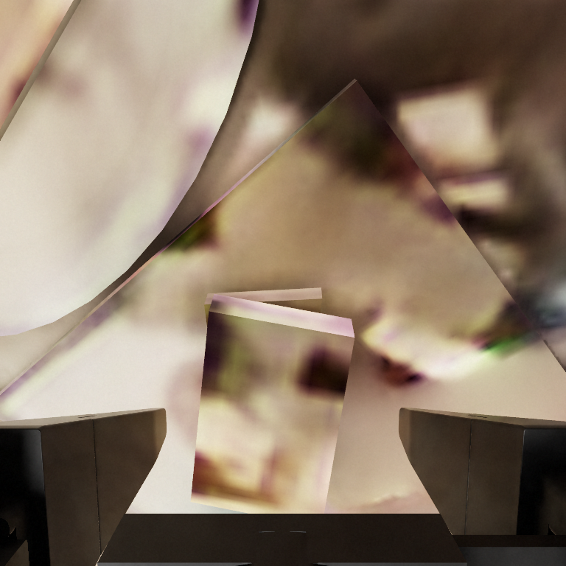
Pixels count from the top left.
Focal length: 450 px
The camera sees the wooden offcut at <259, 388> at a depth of 173 mm.
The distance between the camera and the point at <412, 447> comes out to 149 mm.
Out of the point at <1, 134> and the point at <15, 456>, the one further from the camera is the point at <1, 134>.
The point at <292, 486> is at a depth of 201 mm.
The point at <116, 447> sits 125 mm from the camera.
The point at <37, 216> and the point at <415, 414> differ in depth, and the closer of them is the point at <415, 414>.
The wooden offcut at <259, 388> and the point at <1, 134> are 131 mm apart.
